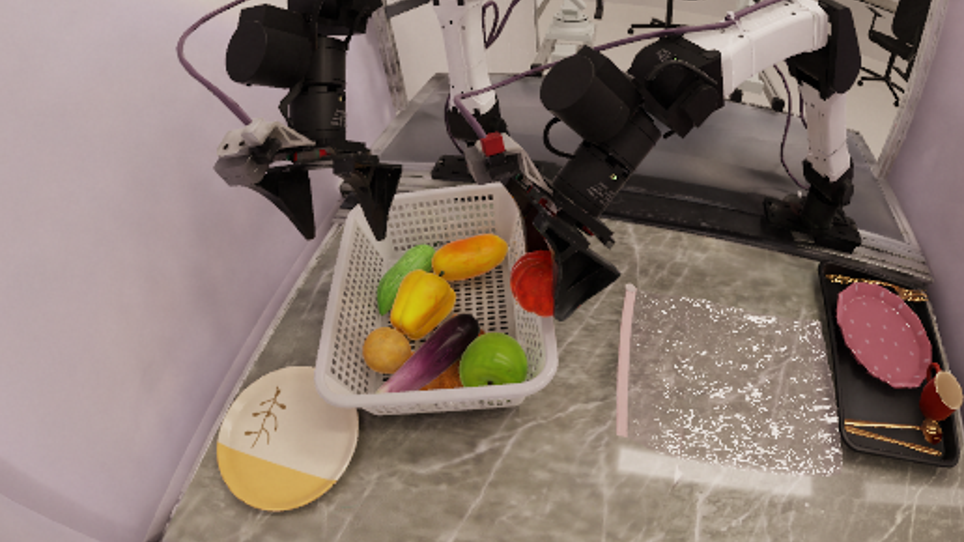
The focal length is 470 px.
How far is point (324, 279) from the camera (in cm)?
75.4
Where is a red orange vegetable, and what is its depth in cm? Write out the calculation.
Location: (537, 294)
Endpoints: (531, 252), (531, 311)
Size in the image = 311 - 252 = 59 px
Physical size ≈ 6.2 cm
Distance = focal length * physical size / size in the image = 470 * 6.2 / 59 = 49.4 cm
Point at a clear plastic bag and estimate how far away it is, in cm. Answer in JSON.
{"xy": [671, 369], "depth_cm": 56.6}
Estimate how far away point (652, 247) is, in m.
0.704
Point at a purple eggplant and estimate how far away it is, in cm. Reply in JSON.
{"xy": [430, 354], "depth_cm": 55.3}
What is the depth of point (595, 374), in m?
0.585
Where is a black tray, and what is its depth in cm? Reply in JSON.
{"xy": [871, 400], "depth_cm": 48.2}
